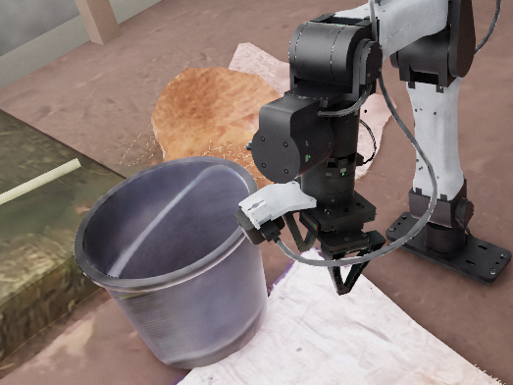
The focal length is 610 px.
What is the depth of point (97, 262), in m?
0.903
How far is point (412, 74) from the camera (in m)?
0.805
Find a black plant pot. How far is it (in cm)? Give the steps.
Position in the image: (160, 235)
Opposite edges: (127, 177), (259, 329)
Apparent size = sqrt((259 - 127)**2 + (329 - 177)**2) = 201 px
Real size ~ 32.2 cm
Depth = focal length * real size / apparent size = 610 * 32.2 / 201 = 97.7 cm
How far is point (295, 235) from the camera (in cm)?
72.9
